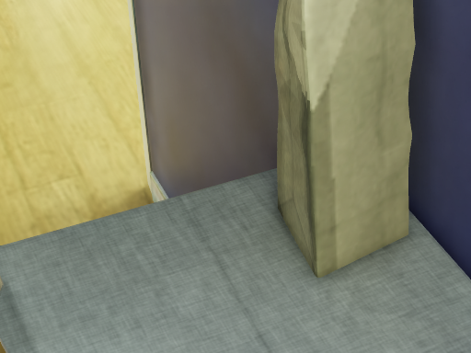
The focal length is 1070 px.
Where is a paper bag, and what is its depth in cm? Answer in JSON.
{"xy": [351, 49], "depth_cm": 101.7}
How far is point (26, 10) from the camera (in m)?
3.207
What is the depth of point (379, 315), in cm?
109.7
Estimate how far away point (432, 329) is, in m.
1.079
